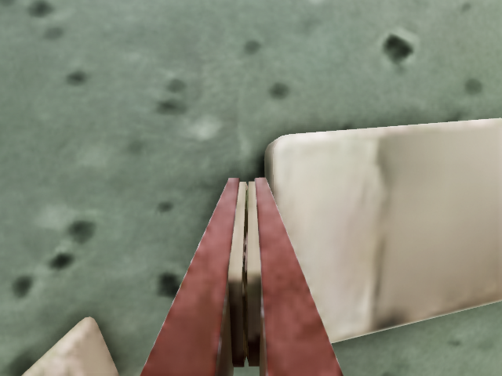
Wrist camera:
In the tool frame, the up-or-down offset from the tool line to the spot at (343,180) is 9 mm up.
To touch the spot at (380,139), the robot must shift its gripper 46 mm right, 22 mm up and 12 mm forward.
Compared with the fingertips, the spot at (343,180) sits off to the side by 32 mm right.
Measured from the fingertips, the spot at (438,205) is 72 mm away.
